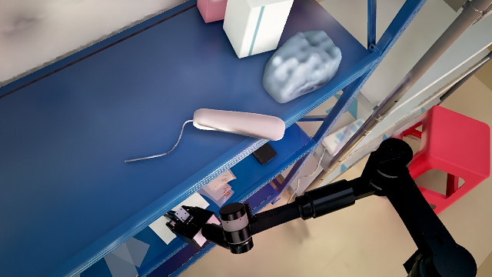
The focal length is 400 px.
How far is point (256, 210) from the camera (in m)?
1.875
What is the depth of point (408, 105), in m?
1.865
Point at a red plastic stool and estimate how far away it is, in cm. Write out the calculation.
Location: (470, 139)
Edge pixels: (423, 112), (474, 187)
Span in pixels = √((474 - 423)² + (187 - 112)²) = 91 px
True span ≈ 42.7 cm
Depth = focal length × true span / span in pixels = 400 × 42.7 / 91 = 187.7 cm
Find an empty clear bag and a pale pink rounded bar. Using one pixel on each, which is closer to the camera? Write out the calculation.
Empty clear bag: at (141, 249), depth ≈ 117.4 cm
Pale pink rounded bar: at (229, 124), depth ≈ 80.1 cm
Compare the depths: 80.1 < 117.4
Answer: pale pink rounded bar
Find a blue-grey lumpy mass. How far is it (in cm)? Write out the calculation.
Location: (285, 73)
Edge pixels: (281, 46), (319, 88)
Span in pixels = √((319 - 281)² + (88 - 46)²) = 57 px
True span ≈ 13.2 cm
Depth = focal length × true span / span in pixels = 400 × 13.2 / 57 = 92.6 cm
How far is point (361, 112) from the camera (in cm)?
179.2
